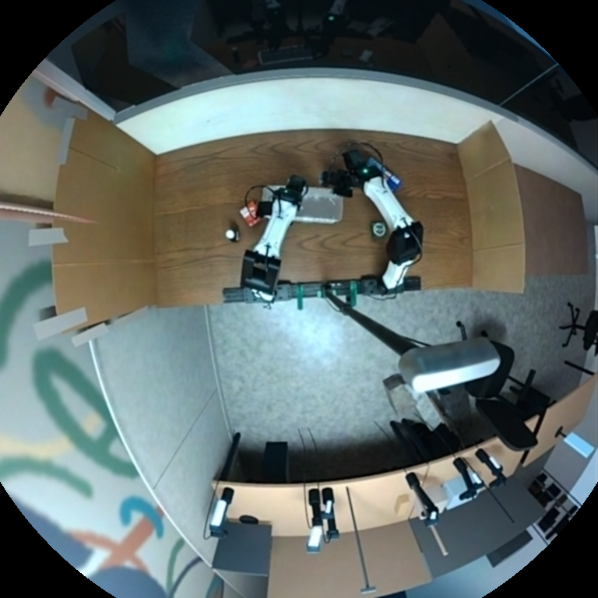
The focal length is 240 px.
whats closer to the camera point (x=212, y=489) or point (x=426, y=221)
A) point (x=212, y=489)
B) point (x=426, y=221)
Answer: B
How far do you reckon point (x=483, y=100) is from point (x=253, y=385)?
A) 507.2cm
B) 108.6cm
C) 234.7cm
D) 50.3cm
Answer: C
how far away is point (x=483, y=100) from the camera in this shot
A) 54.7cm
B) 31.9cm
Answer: A
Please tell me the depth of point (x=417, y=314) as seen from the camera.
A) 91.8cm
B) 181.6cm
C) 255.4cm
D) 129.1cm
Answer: B
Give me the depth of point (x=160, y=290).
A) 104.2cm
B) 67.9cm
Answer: A
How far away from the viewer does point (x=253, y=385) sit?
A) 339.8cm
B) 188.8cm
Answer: B
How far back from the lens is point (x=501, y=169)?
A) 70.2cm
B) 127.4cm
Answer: A
